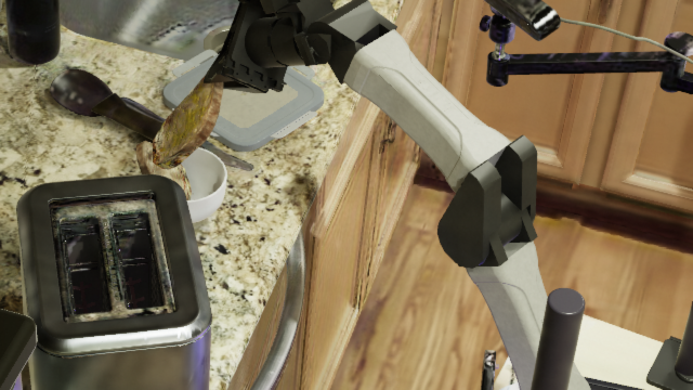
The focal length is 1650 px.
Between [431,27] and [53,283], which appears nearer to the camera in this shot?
[53,283]

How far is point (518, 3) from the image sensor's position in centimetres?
192.7

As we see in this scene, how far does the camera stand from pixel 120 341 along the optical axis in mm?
1661

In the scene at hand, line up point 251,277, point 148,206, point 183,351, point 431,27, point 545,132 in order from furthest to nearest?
point 545,132, point 431,27, point 251,277, point 148,206, point 183,351

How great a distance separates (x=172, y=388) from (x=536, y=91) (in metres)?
1.706

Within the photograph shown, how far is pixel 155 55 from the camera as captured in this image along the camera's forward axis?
91.54 inches

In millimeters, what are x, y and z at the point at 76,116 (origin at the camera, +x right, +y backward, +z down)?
(-362, -2214, -105)

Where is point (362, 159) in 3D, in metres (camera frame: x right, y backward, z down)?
(0.025, -2.683, -0.057)

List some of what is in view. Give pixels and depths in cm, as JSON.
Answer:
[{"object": "dark brown spoon", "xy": [68, 88], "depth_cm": 223.7}]

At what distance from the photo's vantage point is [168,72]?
90.57 inches

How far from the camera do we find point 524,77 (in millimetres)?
3261

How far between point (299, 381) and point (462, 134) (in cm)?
96.6

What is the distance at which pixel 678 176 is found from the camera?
330.9cm

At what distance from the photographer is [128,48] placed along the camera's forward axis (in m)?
2.334

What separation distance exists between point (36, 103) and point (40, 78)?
0.054 metres

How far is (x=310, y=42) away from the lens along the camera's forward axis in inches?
69.50

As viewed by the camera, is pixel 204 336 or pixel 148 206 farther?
pixel 148 206

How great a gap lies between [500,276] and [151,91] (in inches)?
28.18
